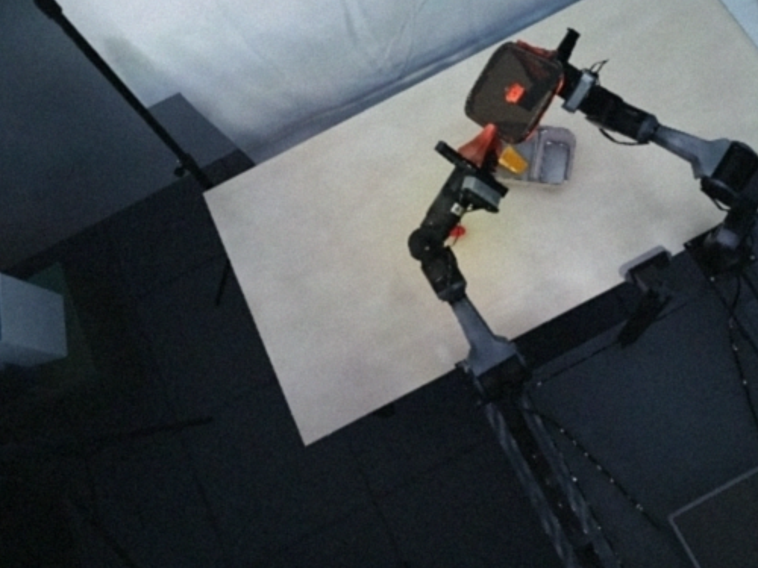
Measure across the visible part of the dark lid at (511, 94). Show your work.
Actual size ~ 14.4 cm
Edges: (493, 125), (537, 51)
Size in pixels = sqrt((537 - 493)**2 + (125 - 51)**2) = 86 px
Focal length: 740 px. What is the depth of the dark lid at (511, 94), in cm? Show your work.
Distance = focal length * actual size / size in pixels = 740 * 14.4 / 86 = 123.9 cm
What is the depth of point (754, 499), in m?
1.496
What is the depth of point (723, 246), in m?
1.531
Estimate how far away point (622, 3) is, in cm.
194.5
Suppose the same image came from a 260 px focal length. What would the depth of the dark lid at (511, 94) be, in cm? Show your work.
Distance = focal length * actual size / size in pixels = 260 * 14.4 / 86 = 43.5 cm
